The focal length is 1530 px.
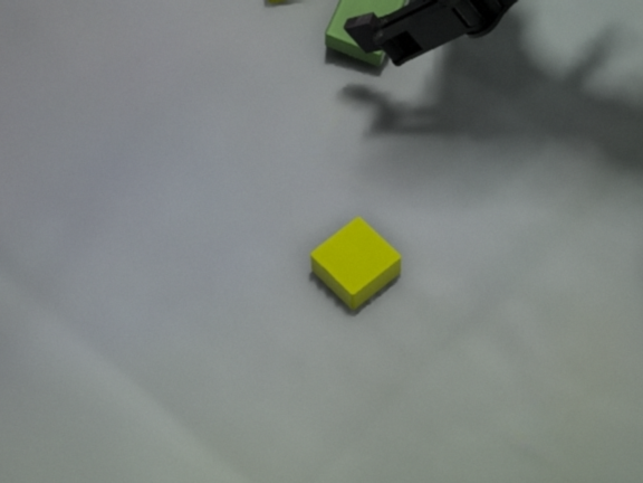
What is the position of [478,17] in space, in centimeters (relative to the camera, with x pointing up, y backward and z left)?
(10.1, -69.1, -7.1)

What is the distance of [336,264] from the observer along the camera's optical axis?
69.7cm

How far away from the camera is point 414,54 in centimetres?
71.0

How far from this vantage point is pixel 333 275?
69.4 cm

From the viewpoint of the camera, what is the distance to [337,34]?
2.498 ft

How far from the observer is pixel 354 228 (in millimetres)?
707

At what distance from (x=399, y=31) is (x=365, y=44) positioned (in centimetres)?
3.7

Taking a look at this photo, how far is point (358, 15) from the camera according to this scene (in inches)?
30.09

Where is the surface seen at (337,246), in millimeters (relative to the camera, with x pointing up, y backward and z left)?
(-2, -702, -7)

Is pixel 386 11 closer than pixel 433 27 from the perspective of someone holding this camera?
No

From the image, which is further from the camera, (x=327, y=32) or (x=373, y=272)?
(x=327, y=32)

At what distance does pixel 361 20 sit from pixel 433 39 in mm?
42

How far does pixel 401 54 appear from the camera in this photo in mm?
713

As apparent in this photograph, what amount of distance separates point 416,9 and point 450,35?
0.02m

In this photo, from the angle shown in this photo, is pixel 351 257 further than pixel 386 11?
No

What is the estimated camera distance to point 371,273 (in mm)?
694

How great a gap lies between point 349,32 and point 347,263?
0.12 metres
